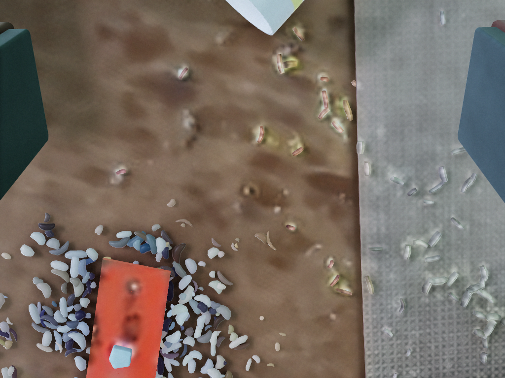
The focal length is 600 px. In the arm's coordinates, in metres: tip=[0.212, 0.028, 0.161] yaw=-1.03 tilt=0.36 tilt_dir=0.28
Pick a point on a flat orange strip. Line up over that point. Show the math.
Flat orange strip: pixel (117, 337)
Where the gripper would land: (222, 89)
Error right in the image: about -0.054 m
Error up in the image: about -0.118 m
Image right, in the arm's axes = (cos(yaw), sin(yaw)) = (cos(-1.03), sin(-1.03)) = (0.515, -0.857)
Image up, in the arm's axes = (-sin(yaw), cos(yaw)) = (0.857, 0.515)
Move = error right * image right + error up * image up = -0.054 * (0.515, -0.857) + (-0.118) * (0.857, 0.515) = (-0.129, -0.014) m
Target = tip + move = (0.212, 0.028) + (-0.129, -0.014) = (0.083, 0.014) m
Length of the move = sqrt((-0.129)^2 + (-0.014)^2) = 0.130 m
Lined up to begin with (within 0.02 m)? 0.130 >= 0.02, so no
